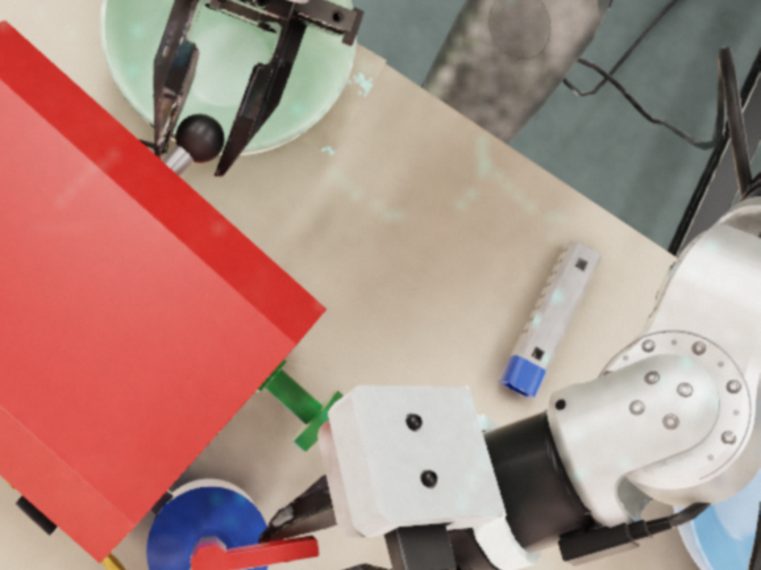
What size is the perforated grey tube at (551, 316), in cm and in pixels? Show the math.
Actual size ≈ 9.2 cm
Edge pixels: (515, 392), (586, 246)
Size in pixels = √((586 - 515)² + (392 - 246)²) = 162 px
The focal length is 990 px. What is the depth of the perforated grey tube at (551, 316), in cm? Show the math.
Depth = focal length × actual size / size in pixels = 990 × 9.2 / 162 = 56.2 cm
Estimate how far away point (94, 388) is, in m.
0.390
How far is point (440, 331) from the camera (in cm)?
55.7
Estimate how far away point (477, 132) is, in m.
0.575
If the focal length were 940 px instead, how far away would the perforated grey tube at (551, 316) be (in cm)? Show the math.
Depth = focal length × actual size / size in pixels = 940 × 9.2 / 162 = 53.4 cm
